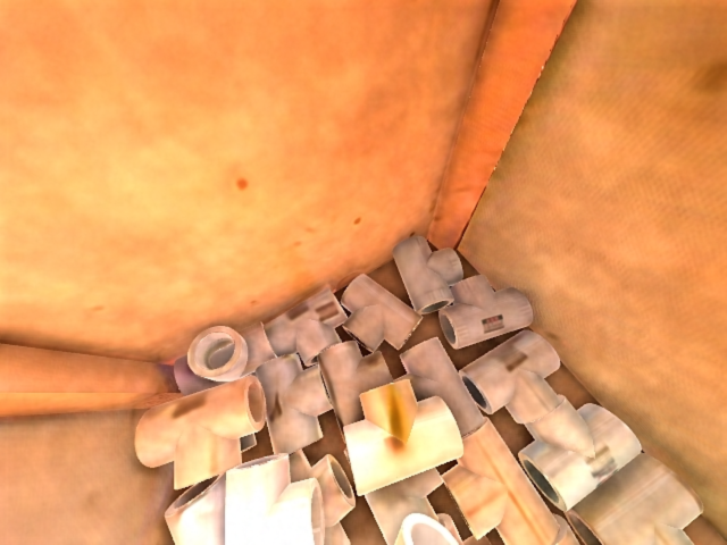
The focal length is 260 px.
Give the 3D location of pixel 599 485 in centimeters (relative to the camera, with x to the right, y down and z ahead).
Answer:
(14.1, 12.8, 15.7)

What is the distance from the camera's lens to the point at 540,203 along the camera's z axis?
154 mm

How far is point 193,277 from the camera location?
0.448 feet

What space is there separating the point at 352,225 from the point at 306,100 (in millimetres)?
87

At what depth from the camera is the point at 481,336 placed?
0.648 feet

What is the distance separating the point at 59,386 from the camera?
0.378 feet

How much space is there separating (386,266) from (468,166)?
117 mm

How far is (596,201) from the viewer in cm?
12.7

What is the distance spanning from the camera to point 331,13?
0.261ft

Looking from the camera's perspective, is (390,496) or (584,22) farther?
(390,496)

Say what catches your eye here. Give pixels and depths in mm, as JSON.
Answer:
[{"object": "white tee fitting", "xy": [420, 444], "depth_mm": 140}]

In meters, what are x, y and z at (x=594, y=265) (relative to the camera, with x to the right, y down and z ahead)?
(0.128, -0.004, 0.145)

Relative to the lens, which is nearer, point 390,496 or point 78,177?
point 78,177

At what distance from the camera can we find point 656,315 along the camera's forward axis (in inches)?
5.13

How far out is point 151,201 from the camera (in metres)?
0.10

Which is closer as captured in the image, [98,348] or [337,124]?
[337,124]

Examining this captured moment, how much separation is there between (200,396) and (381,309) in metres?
0.13

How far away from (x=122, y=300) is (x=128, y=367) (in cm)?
5.8
